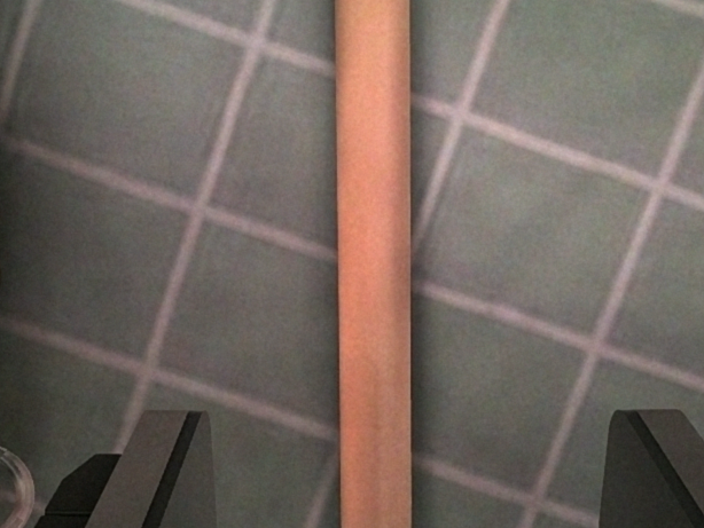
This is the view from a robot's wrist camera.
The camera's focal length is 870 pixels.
Work out how far the wooden drumstick seen at (361, 133) is from the camera's viewpoint. In centimeters, please. Round it.
Answer:
17 cm
Depth of point (258, 310) from the viewer in centimeters? Round it.
Answer:
19 cm
distance camera point (599, 183)
In centimeters, please. Round it.
Answer:
19 cm
Point (478, 411) — depth in centimeters? Round it.
Answer:
19 cm
how far away is point (56, 244) from the wooden drumstick seen at (361, 133)
In centimeters, please. Round it.
Answer:
7 cm
What's the depth of point (326, 250) in this frame in centimeters? Round it.
Answer:
19 cm
